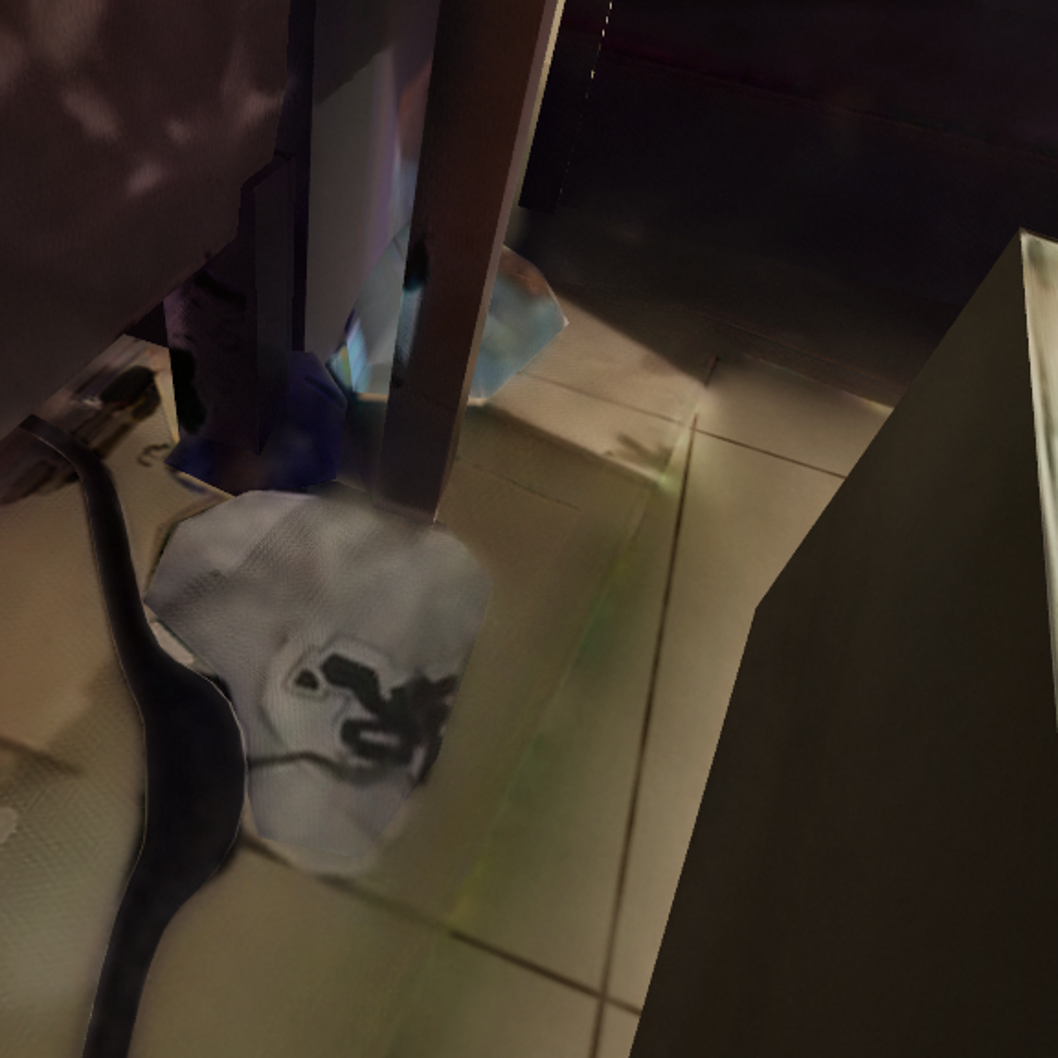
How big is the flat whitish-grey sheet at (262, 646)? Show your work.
Physical size ≈ 16.9 cm
Endpoints: (152, 610), (451, 710)
Size in the image = √((451 - 152)² + (710 - 610)²) = 315 px
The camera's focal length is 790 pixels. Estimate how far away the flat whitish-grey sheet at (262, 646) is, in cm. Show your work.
Distance from the camera = focal length × physical size / size in the image = 790 × 16.9 / 315 = 42.4 cm
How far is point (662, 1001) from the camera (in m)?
0.309
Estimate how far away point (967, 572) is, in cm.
21.9
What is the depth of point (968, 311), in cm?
33.7
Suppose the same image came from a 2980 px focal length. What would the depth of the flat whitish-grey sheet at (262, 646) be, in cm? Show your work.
Distance from the camera = focal length × physical size / size in the image = 2980 × 16.9 / 315 = 159.9 cm
